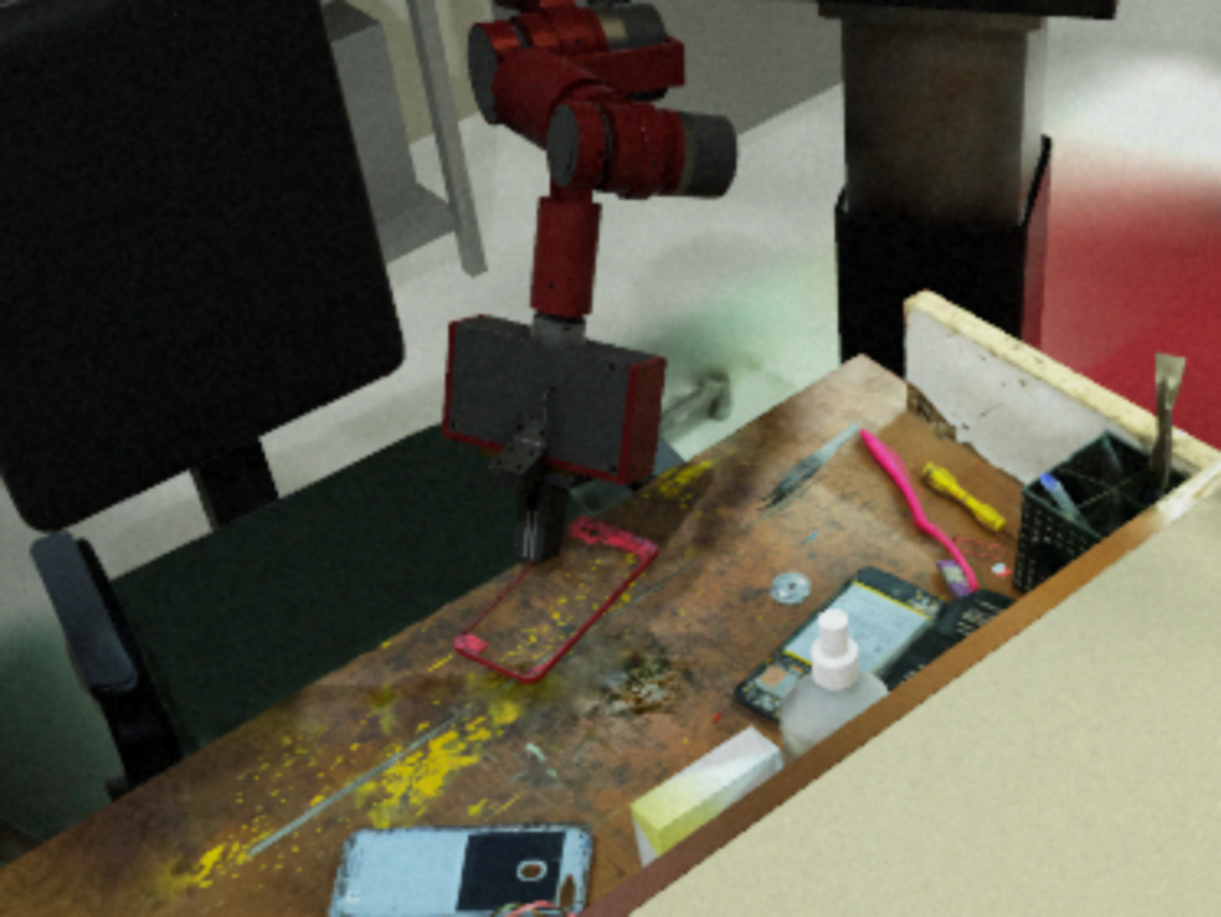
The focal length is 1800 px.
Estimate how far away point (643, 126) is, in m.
1.183
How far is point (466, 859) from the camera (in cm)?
111.4
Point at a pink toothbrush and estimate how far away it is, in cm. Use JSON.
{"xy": [970, 584], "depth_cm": 125.7}
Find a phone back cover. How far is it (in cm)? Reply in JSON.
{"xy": [450, 885], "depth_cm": 110.0}
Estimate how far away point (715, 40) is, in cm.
292.9
